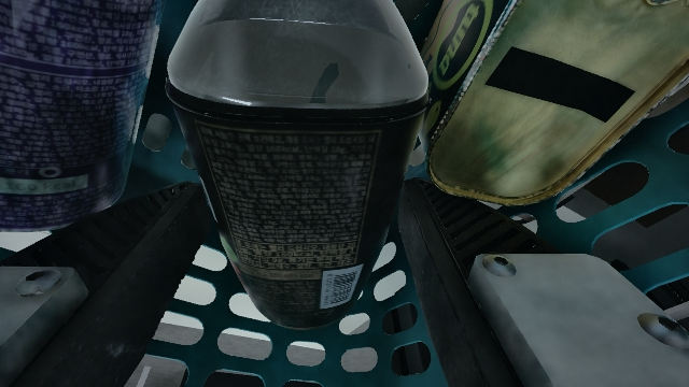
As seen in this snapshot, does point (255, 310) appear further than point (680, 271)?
Yes

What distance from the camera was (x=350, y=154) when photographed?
6.8cm

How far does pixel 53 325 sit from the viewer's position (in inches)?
2.37

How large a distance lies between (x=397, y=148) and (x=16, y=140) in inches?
3.85

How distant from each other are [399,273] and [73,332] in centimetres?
21.2

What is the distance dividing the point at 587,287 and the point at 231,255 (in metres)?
0.098

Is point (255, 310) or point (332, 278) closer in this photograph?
point (332, 278)

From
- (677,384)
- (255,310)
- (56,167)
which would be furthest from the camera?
(255,310)

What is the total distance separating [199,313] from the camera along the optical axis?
0.441 feet

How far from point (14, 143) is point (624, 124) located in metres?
0.170

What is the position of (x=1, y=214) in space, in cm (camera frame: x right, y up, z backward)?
(-10.6, -0.6, -9.0)

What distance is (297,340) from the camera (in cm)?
15.2

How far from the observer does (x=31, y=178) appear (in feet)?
0.277

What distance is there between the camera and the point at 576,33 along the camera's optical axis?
0.070 m

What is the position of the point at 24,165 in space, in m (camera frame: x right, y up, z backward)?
(-0.089, 0.008, -0.080)

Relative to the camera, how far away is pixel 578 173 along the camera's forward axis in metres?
0.097

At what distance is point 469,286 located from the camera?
0.071 metres
